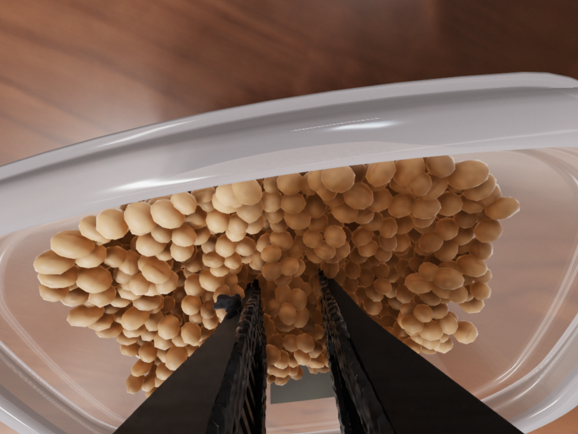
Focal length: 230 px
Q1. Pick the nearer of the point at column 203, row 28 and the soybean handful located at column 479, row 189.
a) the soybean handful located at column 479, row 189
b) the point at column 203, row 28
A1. a) the soybean handful located at column 479, row 189

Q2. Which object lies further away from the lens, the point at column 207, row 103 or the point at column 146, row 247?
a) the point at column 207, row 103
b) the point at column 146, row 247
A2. a) the point at column 207, row 103

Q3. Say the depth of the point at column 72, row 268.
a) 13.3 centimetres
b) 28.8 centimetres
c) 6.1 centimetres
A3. c) 6.1 centimetres

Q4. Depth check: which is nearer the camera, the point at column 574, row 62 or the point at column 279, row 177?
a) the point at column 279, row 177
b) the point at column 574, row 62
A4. a) the point at column 279, row 177

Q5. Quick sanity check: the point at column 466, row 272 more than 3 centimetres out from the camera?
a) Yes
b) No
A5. a) Yes

